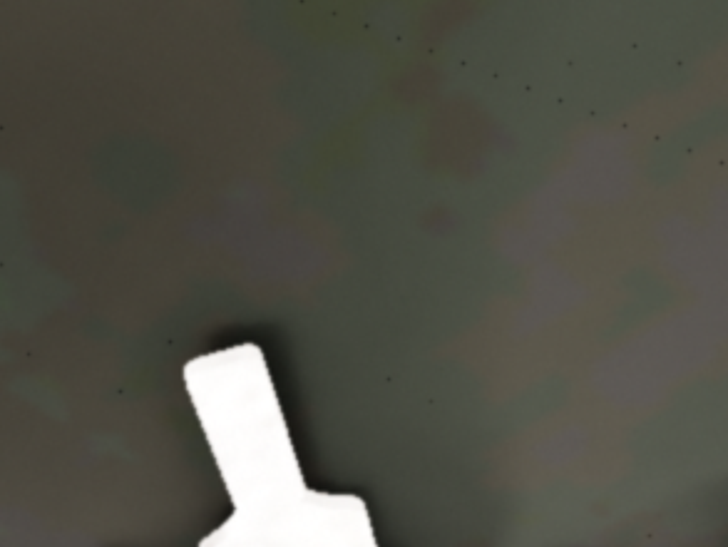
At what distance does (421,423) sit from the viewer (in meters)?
0.118

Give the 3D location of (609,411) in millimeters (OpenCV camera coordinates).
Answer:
(24, 13, 118)

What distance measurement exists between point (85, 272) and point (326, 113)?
2.6 cm

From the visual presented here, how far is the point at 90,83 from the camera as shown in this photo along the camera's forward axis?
9.0cm

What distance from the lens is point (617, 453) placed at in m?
0.123

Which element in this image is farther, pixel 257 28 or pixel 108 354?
pixel 108 354

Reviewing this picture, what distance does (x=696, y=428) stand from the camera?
0.121 metres

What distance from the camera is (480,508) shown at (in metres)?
0.127

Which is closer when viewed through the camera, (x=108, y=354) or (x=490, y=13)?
(x=490, y=13)

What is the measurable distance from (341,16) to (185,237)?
0.025 metres

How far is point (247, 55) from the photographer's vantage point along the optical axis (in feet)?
0.293

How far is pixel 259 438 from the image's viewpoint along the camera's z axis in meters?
0.111

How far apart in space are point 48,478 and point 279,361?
1.14 inches

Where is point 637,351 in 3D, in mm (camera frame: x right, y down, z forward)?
(25, 7, 113)

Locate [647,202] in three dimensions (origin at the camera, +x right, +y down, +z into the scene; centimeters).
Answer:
(2.3, -0.6, 10.1)

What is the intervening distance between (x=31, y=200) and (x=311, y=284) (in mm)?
25

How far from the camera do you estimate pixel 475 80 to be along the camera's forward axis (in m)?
0.092

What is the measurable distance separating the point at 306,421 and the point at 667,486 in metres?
0.038

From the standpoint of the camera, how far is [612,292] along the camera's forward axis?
10.8 centimetres
